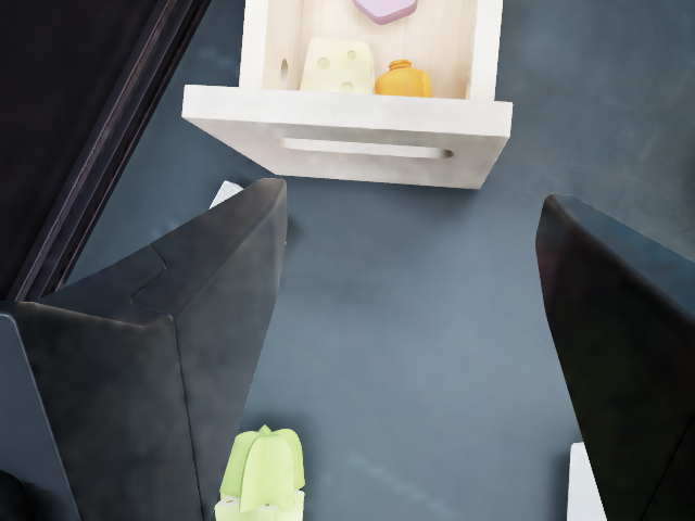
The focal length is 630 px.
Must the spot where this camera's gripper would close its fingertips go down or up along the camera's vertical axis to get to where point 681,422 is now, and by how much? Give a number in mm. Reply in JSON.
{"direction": "down", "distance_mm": 26}

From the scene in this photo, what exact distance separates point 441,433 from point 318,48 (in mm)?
223

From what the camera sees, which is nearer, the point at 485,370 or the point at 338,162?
the point at 338,162

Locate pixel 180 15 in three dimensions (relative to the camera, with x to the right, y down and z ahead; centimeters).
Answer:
(-9.5, -13.9, 35.9)

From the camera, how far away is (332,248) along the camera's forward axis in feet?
1.206

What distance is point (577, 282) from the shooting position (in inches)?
3.66

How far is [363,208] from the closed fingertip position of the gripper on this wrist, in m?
0.253

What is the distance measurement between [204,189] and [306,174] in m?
0.067

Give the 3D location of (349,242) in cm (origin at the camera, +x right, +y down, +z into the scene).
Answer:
(0.1, -1.0, 36.6)

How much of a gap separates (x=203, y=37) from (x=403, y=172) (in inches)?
6.19

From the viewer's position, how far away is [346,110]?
223 mm

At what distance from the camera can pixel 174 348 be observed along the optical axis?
64 millimetres

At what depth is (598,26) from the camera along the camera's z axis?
1.133 feet

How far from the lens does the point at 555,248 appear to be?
101mm

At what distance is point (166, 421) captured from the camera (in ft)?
0.212

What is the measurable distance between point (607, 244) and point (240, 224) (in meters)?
0.050

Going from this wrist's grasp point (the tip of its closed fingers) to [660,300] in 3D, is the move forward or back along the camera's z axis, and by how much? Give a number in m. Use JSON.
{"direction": "back", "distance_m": 0.040}

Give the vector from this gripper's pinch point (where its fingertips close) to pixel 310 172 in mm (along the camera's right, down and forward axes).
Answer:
(-32, -40, 233)

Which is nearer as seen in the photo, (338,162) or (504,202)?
(338,162)

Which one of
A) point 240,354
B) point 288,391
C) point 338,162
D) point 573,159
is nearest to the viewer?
point 240,354

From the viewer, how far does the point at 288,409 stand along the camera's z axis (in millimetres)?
372

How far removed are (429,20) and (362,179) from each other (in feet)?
0.307

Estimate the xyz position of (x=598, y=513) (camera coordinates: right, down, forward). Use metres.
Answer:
(0.123, 0.124, 0.310)

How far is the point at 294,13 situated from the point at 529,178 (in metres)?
0.156

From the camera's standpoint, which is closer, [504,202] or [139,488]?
[139,488]

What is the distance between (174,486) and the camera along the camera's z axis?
69 mm

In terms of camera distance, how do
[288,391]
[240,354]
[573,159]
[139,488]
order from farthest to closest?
[288,391] → [573,159] → [240,354] → [139,488]
